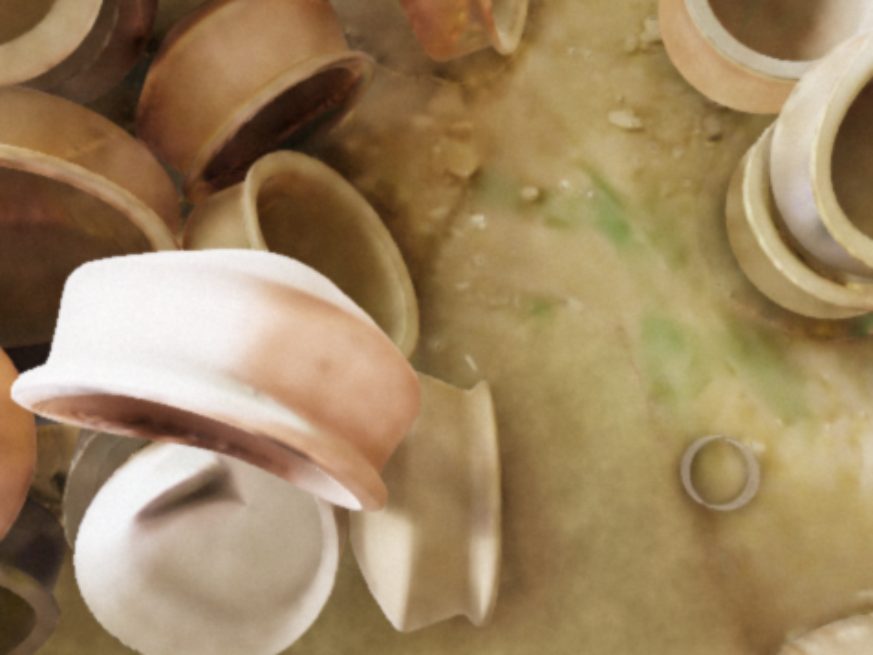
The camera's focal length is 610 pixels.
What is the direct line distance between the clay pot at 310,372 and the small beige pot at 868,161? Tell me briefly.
Close to 34.9 centimeters.
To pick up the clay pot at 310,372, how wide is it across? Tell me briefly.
The clay pot at 310,372: about 12.5 centimeters.
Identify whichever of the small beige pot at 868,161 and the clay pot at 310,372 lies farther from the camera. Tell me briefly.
The small beige pot, it's more distant.
